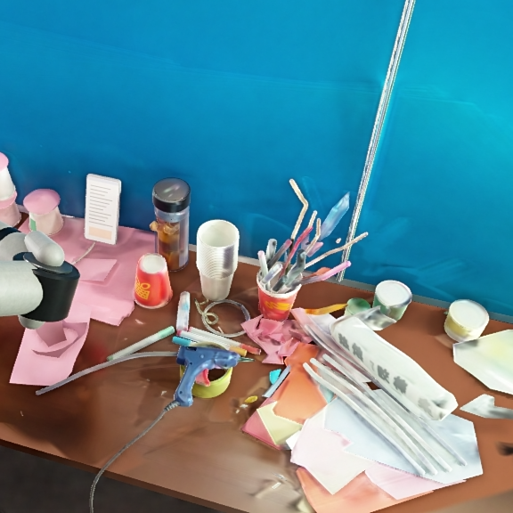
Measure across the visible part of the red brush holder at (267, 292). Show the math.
Physical size ~ 23.5 cm
Edge pixels: (259, 299), (348, 202)
Apparent size = sqrt((348 - 259)**2 + (299 - 202)**2) = 132 px
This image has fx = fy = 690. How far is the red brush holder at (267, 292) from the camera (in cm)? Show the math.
Depth = focal length * physical size / apparent size = 690 * 23.5 / 132 = 122.8 cm
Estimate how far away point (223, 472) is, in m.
1.091
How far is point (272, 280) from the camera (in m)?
1.302
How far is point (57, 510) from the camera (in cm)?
180.0
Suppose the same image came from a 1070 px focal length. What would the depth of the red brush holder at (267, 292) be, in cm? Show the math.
Depth = focal length * physical size / apparent size = 1070 * 23.5 / 132 = 190.5 cm
